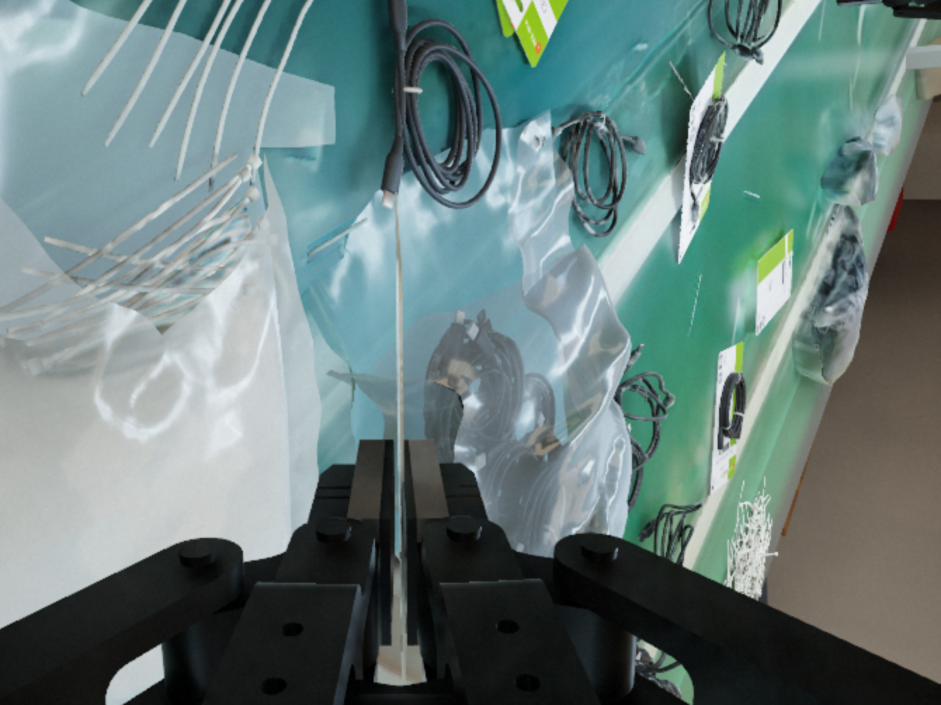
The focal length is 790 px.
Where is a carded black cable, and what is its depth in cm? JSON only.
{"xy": [729, 437], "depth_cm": 98.9}
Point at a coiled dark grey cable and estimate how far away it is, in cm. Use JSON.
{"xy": [409, 89], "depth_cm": 39.2}
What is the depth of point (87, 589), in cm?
10.1
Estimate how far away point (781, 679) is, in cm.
8.3
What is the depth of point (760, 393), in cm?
113.2
